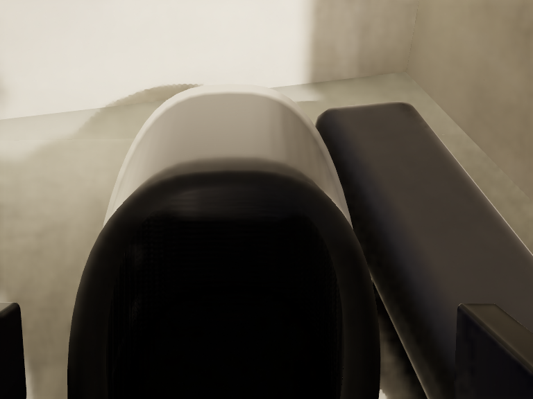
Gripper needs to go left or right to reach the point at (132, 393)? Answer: left
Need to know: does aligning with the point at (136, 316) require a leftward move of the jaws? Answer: yes
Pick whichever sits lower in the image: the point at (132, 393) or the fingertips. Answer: the point at (132, 393)
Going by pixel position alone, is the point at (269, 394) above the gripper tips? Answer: no
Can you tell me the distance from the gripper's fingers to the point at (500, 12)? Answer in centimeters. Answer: 21 centimeters
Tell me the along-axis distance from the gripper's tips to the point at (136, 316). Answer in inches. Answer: 1 inch
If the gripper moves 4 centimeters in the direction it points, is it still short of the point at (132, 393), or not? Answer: no
